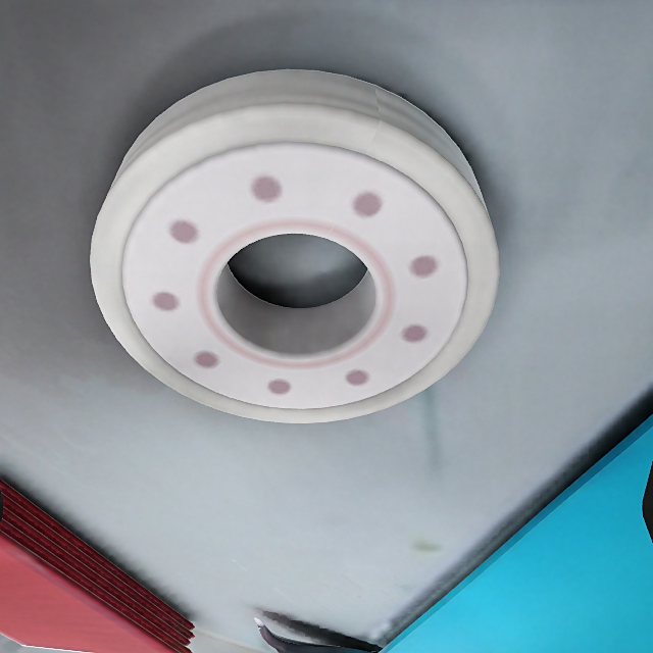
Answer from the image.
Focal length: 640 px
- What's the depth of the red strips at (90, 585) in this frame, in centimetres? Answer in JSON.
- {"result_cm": 14.7}
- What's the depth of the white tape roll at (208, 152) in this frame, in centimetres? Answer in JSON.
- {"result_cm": 7.0}
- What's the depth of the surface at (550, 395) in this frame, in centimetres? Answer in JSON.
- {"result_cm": 11.6}
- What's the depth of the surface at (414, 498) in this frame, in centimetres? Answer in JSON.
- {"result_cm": 14.0}
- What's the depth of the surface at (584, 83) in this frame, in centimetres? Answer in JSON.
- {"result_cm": 7.7}
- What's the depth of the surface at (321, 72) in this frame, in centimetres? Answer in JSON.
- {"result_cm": 7.4}
